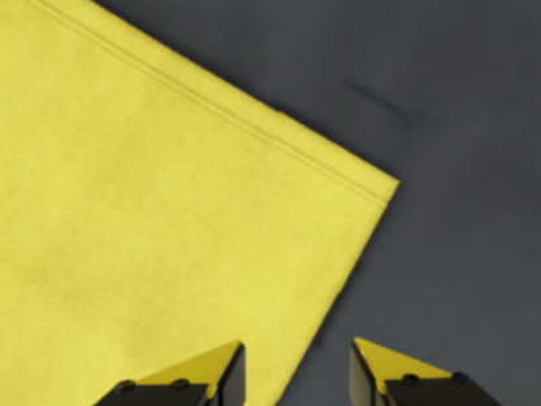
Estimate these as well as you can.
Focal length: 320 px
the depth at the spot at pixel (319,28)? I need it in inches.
7.6 inches.
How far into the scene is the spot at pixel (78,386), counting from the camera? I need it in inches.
7.1 inches.
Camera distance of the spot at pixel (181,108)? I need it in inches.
7.4 inches.
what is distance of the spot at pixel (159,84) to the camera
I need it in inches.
7.5 inches.
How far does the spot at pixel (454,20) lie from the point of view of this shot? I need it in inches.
7.5 inches.
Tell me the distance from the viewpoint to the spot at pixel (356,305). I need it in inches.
7.0 inches.
